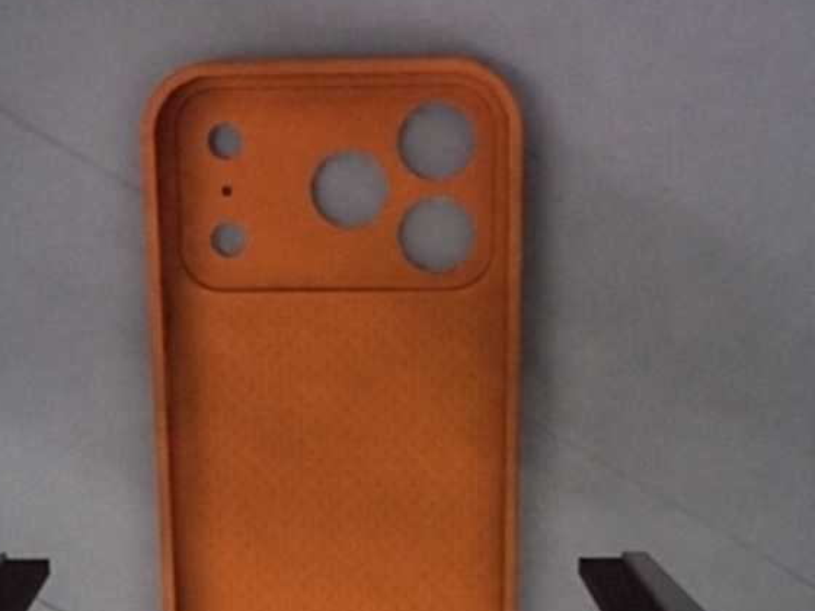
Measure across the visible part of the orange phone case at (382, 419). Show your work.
Physical span ≈ 7.4 cm
Opposite edges: (154, 419), (519, 419)
Apparent span = 519 - 154 = 365 px
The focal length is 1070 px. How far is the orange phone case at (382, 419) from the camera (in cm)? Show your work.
Distance from the camera = focal length × physical span / apparent span = 1070 × 7.4 / 365 = 21.7 cm
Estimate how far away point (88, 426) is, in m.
0.235
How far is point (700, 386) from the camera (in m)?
0.226
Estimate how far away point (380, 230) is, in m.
0.223
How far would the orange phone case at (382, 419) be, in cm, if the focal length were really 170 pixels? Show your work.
Distance from the camera = focal length × physical span / apparent span = 170 × 7.4 / 365 = 3.4 cm
